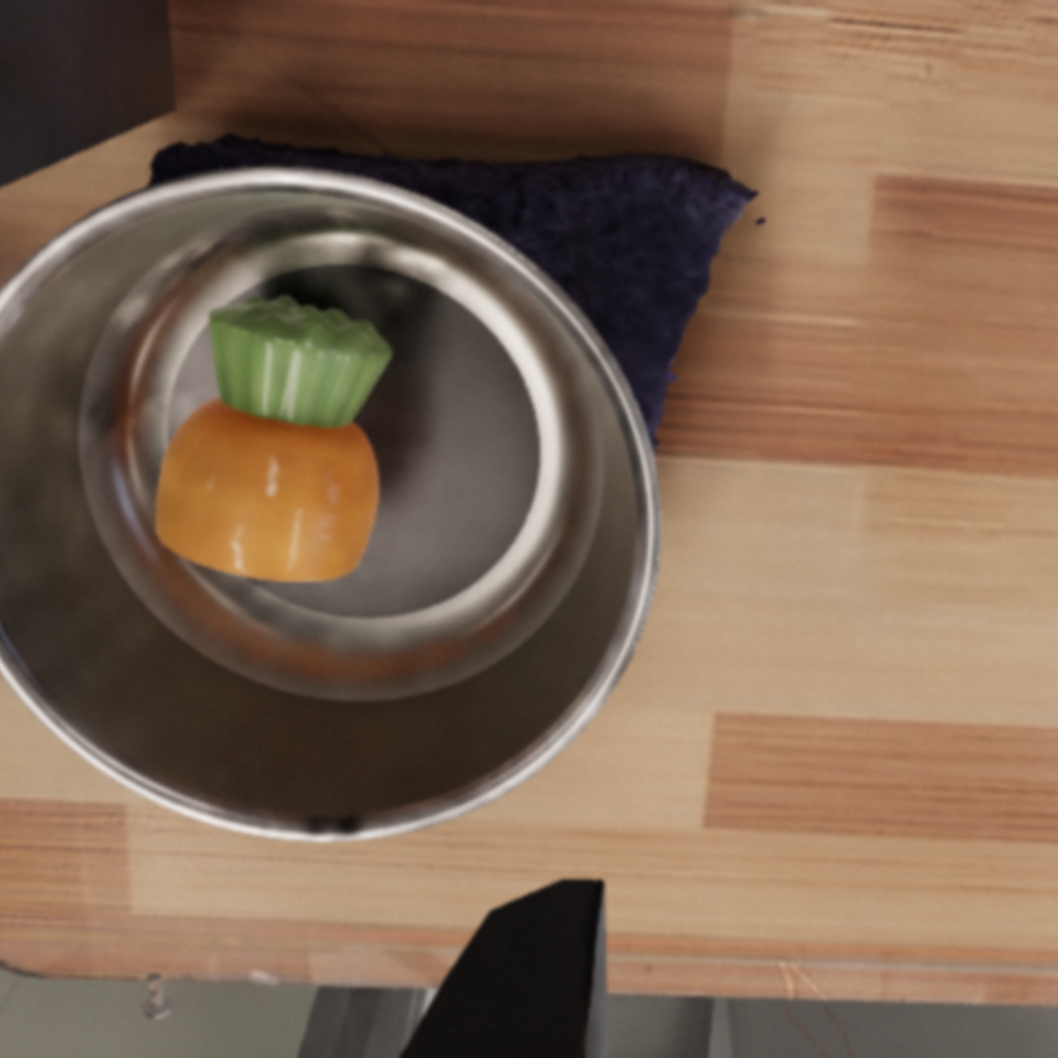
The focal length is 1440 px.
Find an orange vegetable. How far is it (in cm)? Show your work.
Position in the image: (287, 417)
Edge pixels: (251, 577), (305, 306)
Size in the image = sqrt((305 - 251)^2 + (577 - 306)^2) = 276 px
Actual size ≈ 4.7 cm
Depth = focal length * actual size / size in the image = 1440 * 4.7 / 276 = 24.5 cm
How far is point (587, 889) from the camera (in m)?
0.147
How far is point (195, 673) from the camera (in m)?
0.273
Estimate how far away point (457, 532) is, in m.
0.284
